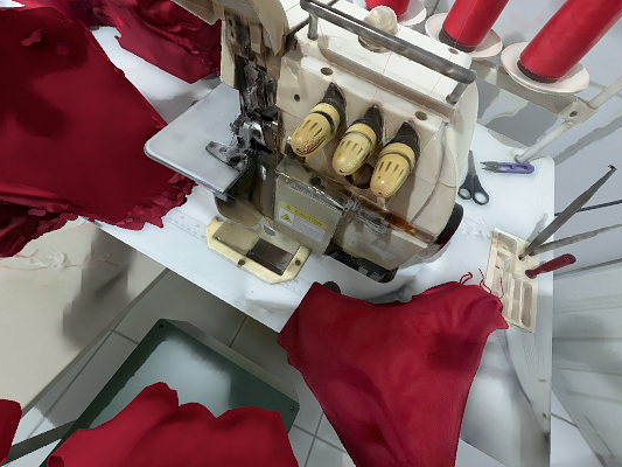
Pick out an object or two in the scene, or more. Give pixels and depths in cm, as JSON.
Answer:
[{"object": "cream thread stand", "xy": [560, 92], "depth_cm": 29.1}, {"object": "grey sewing machine plate", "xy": [186, 138], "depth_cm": 24.4}]

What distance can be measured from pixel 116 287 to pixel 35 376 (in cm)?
19.4

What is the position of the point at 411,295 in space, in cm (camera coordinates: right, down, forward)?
(13.7, 8.4, 29.3)

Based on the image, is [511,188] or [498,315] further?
[511,188]

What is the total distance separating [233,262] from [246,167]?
0.124 metres

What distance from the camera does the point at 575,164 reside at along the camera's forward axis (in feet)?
1.754

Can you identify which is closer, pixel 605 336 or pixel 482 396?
pixel 482 396

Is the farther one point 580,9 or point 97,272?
point 97,272

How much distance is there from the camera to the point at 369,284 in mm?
295

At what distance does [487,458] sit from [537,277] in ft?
3.358

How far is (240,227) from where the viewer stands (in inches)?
12.97

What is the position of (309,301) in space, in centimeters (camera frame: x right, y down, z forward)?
(0.0, 7.4, 24.2)

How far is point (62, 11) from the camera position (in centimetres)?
41.0

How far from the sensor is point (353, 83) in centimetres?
15.2

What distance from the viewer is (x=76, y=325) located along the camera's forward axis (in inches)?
19.79

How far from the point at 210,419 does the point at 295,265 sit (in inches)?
7.73

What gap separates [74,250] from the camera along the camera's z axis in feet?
1.843

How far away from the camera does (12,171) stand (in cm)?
23.6
